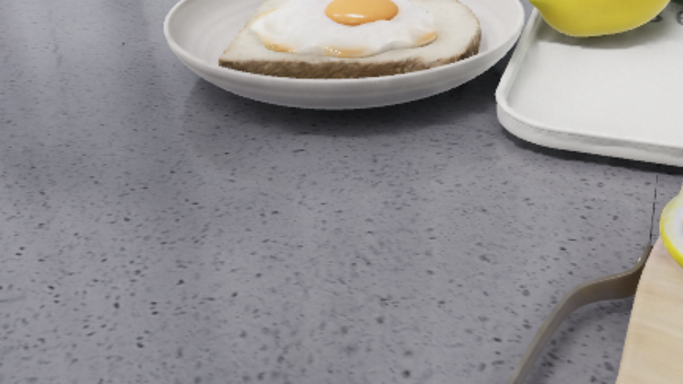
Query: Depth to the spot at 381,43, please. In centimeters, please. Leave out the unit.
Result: 35.2
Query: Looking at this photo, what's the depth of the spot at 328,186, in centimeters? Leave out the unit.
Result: 28.9
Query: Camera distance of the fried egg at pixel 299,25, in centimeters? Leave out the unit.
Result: 36.7
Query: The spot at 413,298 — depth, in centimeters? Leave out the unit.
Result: 23.0
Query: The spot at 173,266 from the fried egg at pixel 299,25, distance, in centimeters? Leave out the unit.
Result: 16.7
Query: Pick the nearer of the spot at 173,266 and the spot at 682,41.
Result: spot at 173,266
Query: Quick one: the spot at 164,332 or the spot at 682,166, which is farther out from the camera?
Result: spot at 682,166
